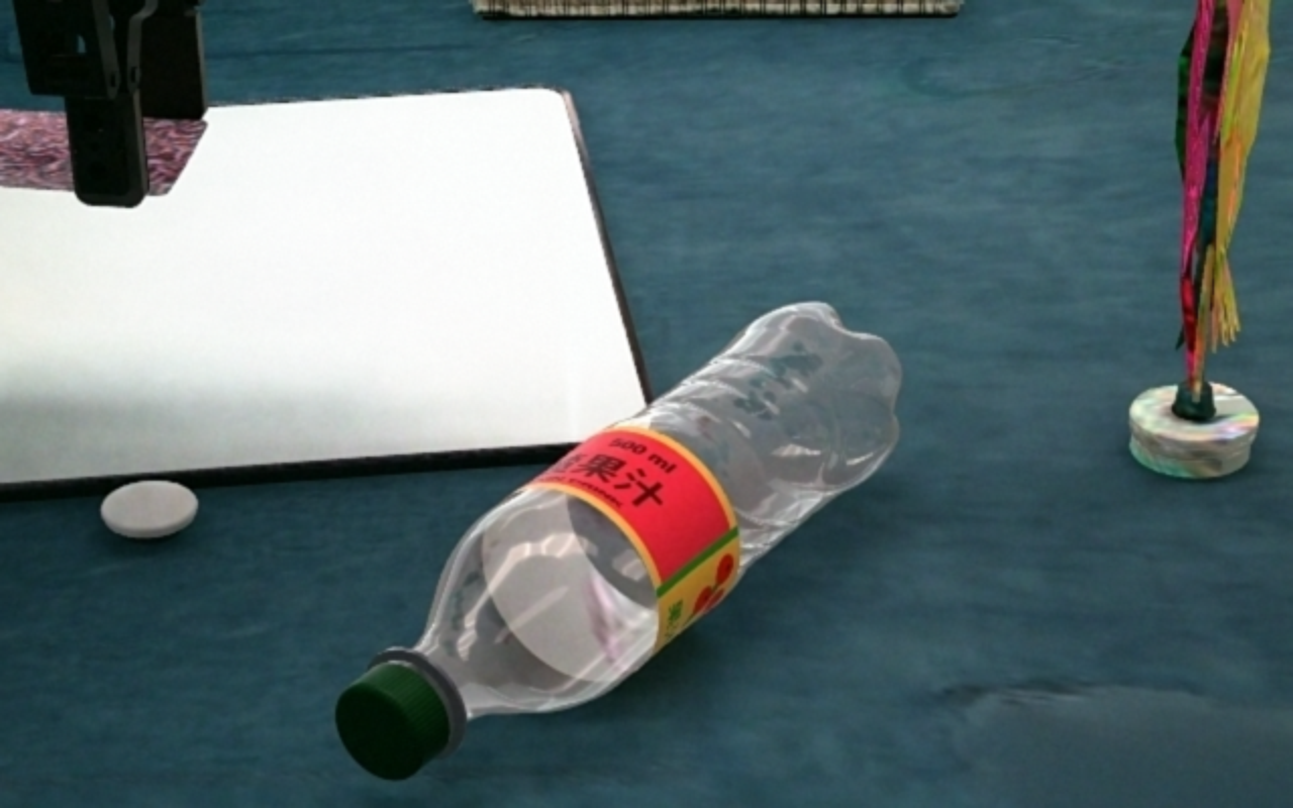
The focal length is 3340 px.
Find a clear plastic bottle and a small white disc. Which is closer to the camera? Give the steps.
Clear plastic bottle: at (516, 576), depth ≈ 92.3 cm
Small white disc: at (160, 520), depth ≈ 103.7 cm
Depths: 92.3 < 103.7
Answer: clear plastic bottle
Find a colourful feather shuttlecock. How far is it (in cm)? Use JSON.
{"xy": [1221, 140], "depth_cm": 102.9}
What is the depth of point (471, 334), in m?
1.16
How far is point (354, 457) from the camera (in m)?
1.08
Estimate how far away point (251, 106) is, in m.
1.33
